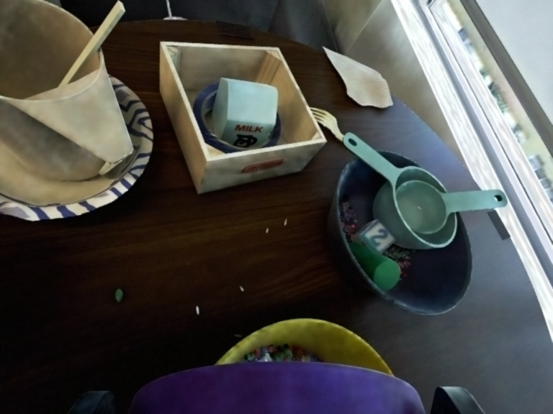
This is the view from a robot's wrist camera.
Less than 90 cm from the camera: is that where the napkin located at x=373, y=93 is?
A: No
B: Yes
B: Yes
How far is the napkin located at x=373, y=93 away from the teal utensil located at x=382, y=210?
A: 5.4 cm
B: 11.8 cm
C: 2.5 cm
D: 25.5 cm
D: 25.5 cm
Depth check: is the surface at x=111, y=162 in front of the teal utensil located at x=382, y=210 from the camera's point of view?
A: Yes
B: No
A: Yes
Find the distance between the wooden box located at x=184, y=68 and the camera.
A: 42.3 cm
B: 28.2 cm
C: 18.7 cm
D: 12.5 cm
B: 28.2 cm
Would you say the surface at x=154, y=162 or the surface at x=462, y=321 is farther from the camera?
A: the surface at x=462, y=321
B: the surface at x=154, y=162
A: the surface at x=462, y=321
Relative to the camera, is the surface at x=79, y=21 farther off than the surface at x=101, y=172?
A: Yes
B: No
B: No
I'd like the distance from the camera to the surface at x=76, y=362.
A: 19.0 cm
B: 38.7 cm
A: 19.0 cm
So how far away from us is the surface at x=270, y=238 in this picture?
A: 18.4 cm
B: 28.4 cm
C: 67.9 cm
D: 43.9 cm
B: 28.4 cm
